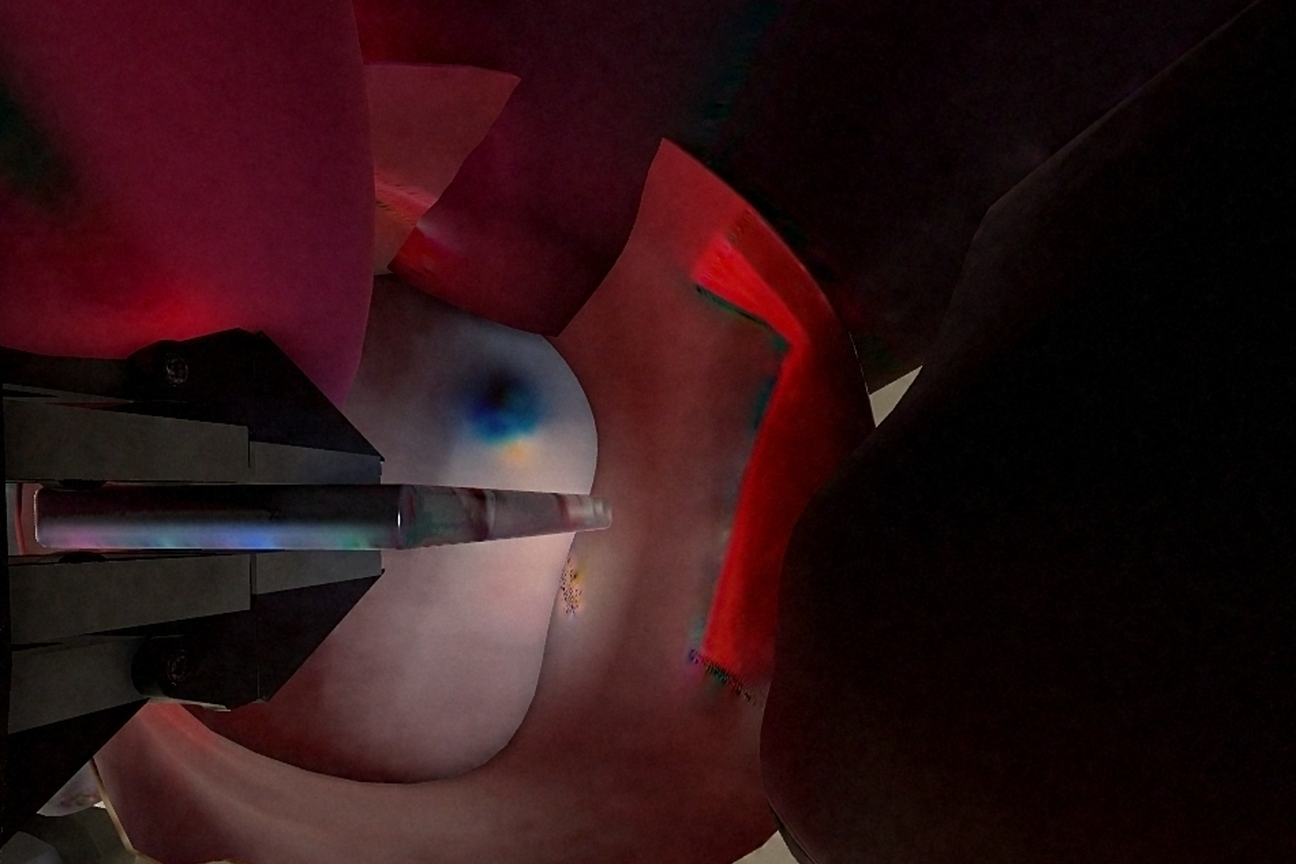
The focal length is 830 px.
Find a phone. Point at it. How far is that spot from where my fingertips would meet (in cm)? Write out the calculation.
Where the fingertips would meet: at (309, 515), depth ≈ 15.8 cm
Phone: at (109, 513), depth ≈ 13.5 cm
Forward = object depth − fingertip depth = 13.5 − 15.8 = -2.3 cm
Right of the fingertips ≈ -2.1 cm
Down from the fingertips ≈ 0.0 cm
Distance = √(forward² + right² + down²) = √((-2.3)² + (-2.1)² + 0.0²) = 3.1 cm
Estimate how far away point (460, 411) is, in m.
0.473
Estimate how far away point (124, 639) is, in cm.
10.5
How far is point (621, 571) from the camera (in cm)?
43.1
